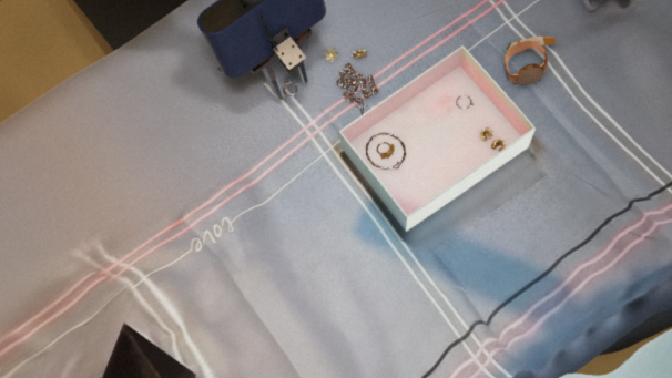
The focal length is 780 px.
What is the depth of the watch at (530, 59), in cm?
104.6
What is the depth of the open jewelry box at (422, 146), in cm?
101.0
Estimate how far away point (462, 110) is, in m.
1.056
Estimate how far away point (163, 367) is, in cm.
96.8
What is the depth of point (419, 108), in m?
1.065
